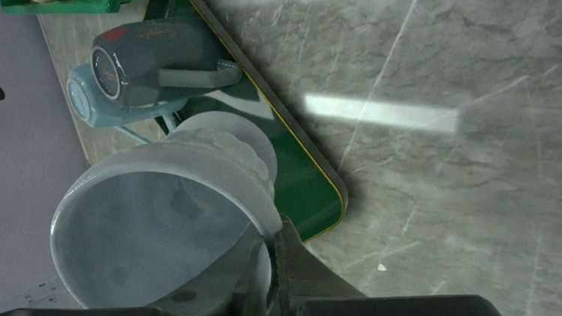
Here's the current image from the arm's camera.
1. How far back from the lens is the dark grey blue mug at (197, 63), in centimeters?
32.1cm from the camera.
2. What's the camera depth reading for the surface at (222, 238), in centimeters?
That's 19.2cm.
3. For the surface at (255, 37) and the surface at (390, 7), whose distance to the camera is larger?
Looks like the surface at (255, 37).
4. what depth is the surface at (239, 15) at
I need it in centimeters.
Roughly 32.8cm from the viewpoint.
